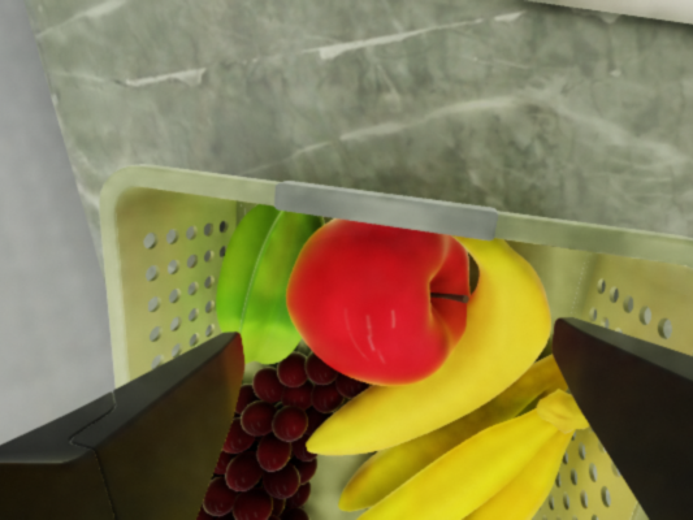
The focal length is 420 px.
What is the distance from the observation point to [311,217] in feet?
0.637

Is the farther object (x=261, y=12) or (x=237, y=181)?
(x=261, y=12)

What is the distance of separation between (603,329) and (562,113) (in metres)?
0.128

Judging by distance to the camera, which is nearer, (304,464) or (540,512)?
(540,512)

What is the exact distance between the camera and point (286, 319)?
207 mm

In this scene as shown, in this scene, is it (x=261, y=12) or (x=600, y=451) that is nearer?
(x=600, y=451)

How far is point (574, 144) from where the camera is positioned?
0.185 m

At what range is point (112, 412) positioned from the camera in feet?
0.216

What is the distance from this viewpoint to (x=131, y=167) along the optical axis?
0.494 feet

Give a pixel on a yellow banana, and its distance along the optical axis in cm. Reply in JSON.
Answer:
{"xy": [475, 377], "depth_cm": 18.2}

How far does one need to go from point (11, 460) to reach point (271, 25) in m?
0.206

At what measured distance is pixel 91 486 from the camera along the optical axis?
55 millimetres

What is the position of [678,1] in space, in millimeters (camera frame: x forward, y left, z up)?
(142, -116, 91)

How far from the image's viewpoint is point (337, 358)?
0.527 ft

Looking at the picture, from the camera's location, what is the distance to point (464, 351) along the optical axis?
18.4 centimetres

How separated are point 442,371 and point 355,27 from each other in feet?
0.541

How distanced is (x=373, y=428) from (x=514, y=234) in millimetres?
130

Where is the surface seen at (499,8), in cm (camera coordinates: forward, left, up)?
(17.9, -6.6, 10.9)
